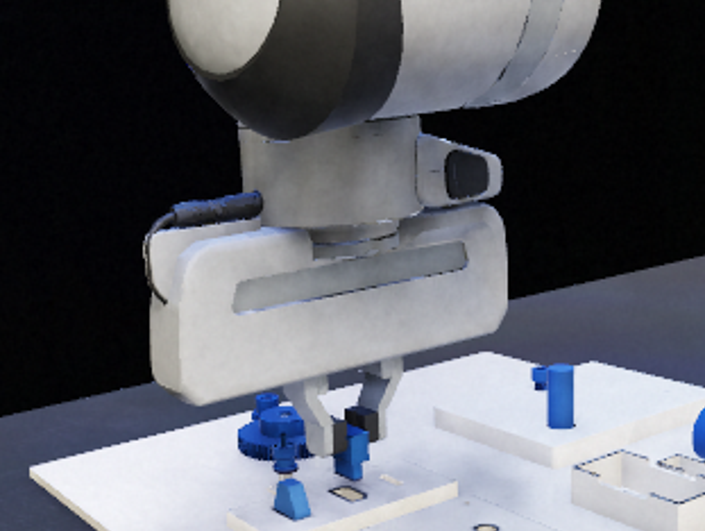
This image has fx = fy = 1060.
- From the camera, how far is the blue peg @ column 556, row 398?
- 62.6 centimeters.
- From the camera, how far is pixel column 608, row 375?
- 73.3 centimeters.
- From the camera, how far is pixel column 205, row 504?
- 57.0 centimeters.
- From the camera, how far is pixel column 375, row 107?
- 38.9 centimeters.
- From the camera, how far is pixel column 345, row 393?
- 76.5 centimeters.
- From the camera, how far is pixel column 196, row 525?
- 54.4 centimeters.
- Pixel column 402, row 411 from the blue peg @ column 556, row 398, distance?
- 12.7 centimeters.
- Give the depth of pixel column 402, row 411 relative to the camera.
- 71.8 centimeters.
